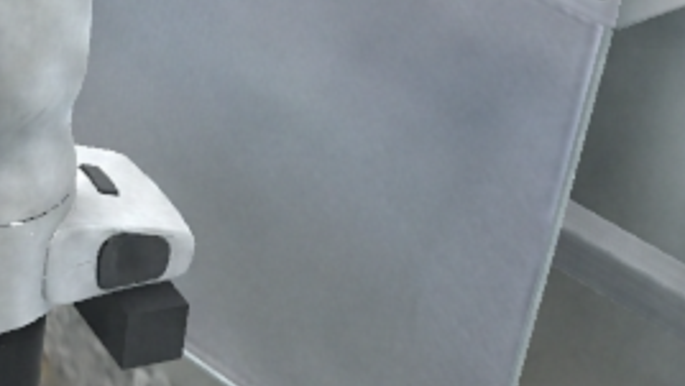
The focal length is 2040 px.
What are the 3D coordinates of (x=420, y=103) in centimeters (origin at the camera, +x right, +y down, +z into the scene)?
(3.1, -3.6, 81.8)

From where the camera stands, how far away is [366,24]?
830mm

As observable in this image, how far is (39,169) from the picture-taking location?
71.4 cm

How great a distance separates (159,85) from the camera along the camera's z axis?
92.6 centimetres

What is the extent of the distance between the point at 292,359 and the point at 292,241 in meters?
0.054

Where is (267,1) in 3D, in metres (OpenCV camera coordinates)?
(-0.031, -0.081, 0.867)

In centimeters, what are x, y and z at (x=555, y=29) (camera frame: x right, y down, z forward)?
(8.0, -6.1, 76.3)

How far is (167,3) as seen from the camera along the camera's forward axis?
91.1 centimetres

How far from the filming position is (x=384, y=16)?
0.822 m

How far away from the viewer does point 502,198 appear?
2.618 feet

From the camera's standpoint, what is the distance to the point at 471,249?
81.4 centimetres

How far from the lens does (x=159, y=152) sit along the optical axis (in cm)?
93.5

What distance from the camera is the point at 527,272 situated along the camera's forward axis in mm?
796

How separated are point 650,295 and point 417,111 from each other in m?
0.121
